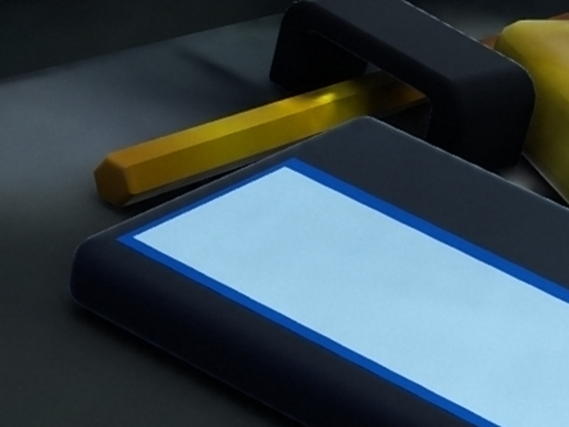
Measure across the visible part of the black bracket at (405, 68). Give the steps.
Physical span ≈ 4.0 cm
Edge pixels: (282, 19), (531, 119)
Span in the image = √((531 − 282)² + (119 − 19)²) = 268 px
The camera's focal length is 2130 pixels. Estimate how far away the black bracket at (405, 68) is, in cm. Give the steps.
Distance = focal length × physical span / span in the image = 2130 × 4.0 / 268 = 31.8 cm
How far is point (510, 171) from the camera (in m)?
0.32
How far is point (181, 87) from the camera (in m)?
0.31
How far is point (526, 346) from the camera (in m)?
0.25
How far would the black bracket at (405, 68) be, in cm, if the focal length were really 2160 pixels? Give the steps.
Distance = focal length × physical span / span in the image = 2160 × 4.0 / 268 = 32.2 cm
